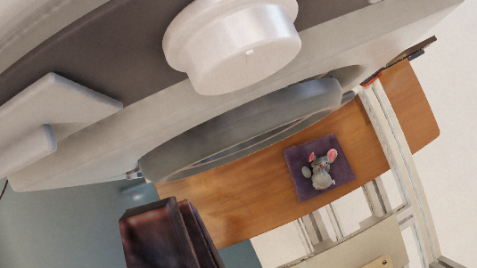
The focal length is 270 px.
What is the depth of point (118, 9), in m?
0.061
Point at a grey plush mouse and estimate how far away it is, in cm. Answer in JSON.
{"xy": [323, 166], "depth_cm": 42.9}
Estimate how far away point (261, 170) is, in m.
0.486
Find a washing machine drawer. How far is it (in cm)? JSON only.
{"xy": [29, 128], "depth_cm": 8.8}
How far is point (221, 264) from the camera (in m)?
0.123
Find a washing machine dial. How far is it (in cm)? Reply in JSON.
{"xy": [246, 35], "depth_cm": 7.1}
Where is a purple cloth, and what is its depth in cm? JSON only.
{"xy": [342, 168], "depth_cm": 46.6}
